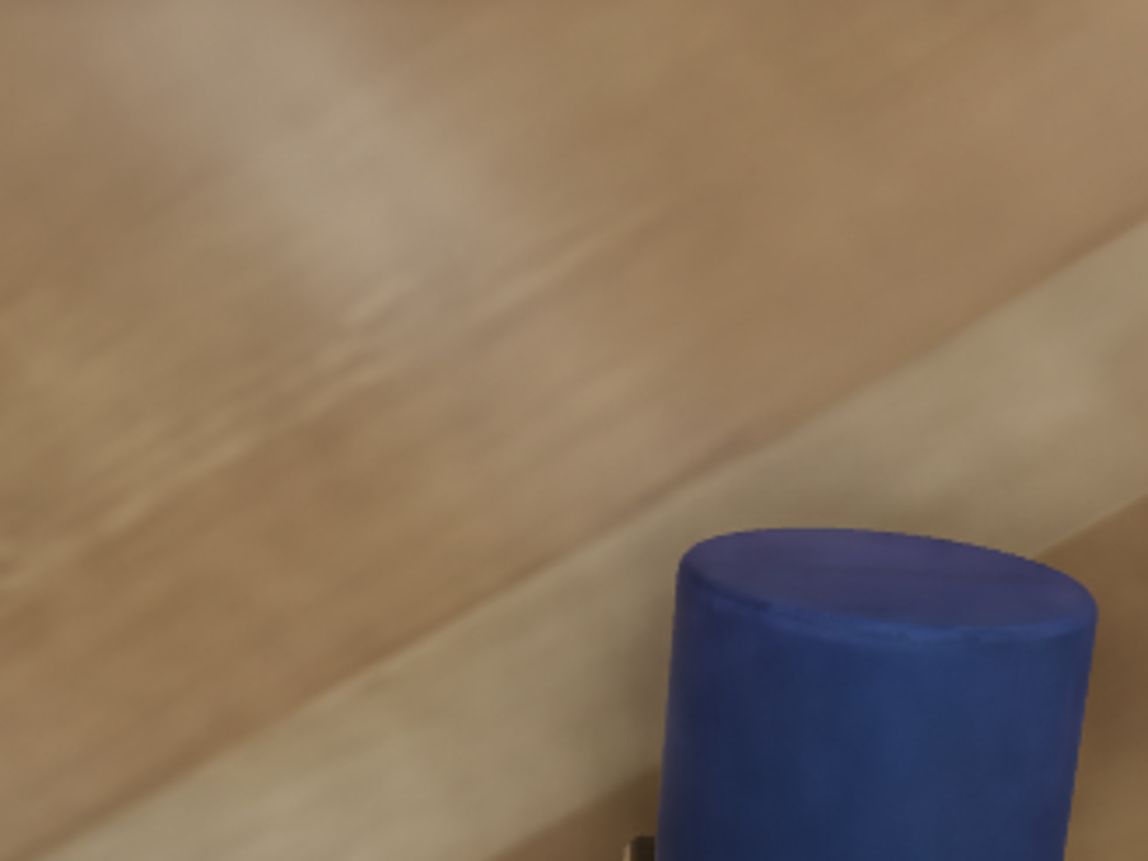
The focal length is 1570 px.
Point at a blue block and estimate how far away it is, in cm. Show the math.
Location: (838, 789)
Edges: (658, 810), (1067, 842)
Size in pixels = sqrt((1067 - 658)**2 + (842 - 810)**2) = 410 px
Actual size ~ 3.6 cm
Depth = focal length * actual size / size in pixels = 1570 * 3.6 / 410 = 13.8 cm
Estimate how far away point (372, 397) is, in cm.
16.6
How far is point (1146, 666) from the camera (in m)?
0.17
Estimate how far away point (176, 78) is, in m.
0.16
